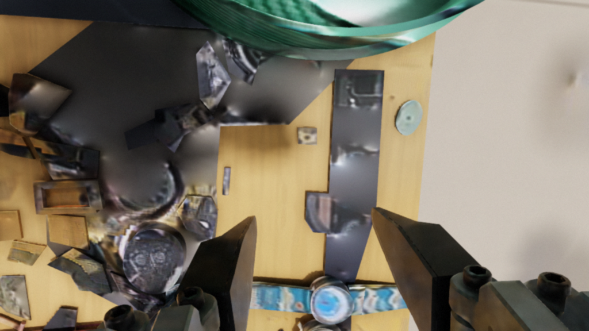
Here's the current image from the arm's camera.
**Guess how far the silver scrap at [217, 86] is from the lens. Give it in centimetres.**
about 20.3 centimeters

**Depth to the grey scrap at [16, 297], please. Give it in centimetres.**
about 21.9 centimeters

**Which is further off, the spot at [406, 214] or the spot at [459, 135]?**
the spot at [459, 135]

